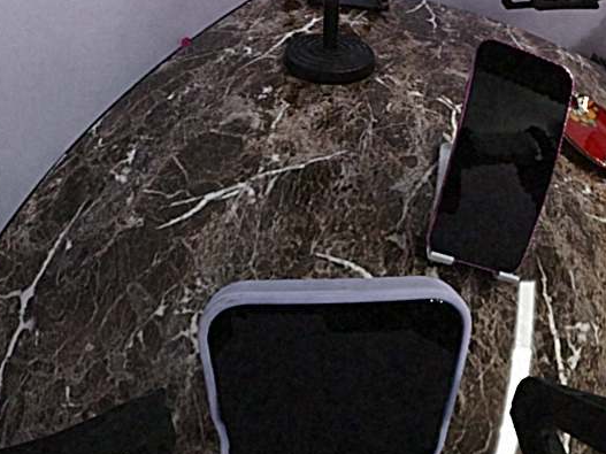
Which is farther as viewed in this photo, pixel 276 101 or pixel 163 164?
pixel 276 101

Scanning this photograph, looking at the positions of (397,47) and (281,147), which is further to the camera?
(397,47)

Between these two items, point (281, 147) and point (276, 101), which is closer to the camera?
point (281, 147)

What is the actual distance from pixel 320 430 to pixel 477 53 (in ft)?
0.704

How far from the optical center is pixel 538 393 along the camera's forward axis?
0.066 meters

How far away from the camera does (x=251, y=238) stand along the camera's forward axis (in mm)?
248

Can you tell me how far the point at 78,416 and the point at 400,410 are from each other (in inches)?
8.10

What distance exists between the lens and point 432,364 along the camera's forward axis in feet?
0.289

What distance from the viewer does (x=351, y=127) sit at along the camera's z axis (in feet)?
1.041

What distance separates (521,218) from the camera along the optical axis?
0.641 ft

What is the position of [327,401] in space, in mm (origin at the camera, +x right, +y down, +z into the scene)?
(7, 50, 91)

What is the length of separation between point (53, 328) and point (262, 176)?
0.207 metres

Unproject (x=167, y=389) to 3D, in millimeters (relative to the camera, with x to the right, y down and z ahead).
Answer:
(-84, 99, 187)

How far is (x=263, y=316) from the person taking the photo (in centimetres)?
8.5

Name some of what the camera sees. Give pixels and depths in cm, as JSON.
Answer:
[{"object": "red flowered plate", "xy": [589, 132], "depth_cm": 32.7}, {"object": "empty black phone stand", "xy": [375, 0], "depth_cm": 51.1}, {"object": "tall black phone stand", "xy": [350, 56], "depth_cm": 36.2}]

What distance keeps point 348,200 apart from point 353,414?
19.1cm

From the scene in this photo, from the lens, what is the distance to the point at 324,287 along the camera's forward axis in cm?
8.6

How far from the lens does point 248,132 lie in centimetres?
31.4
